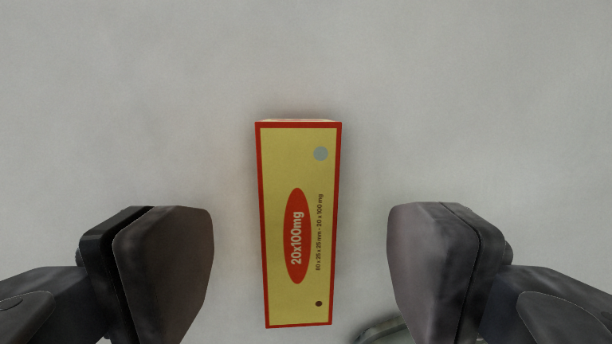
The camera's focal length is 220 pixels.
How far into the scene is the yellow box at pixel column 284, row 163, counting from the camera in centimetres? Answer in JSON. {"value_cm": 7.0}
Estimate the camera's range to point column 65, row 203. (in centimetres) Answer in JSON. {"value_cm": 9.5}
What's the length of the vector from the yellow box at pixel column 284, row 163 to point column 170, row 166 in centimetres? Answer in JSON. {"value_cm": 5.6}
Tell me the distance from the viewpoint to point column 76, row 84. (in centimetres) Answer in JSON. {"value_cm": 8.3}
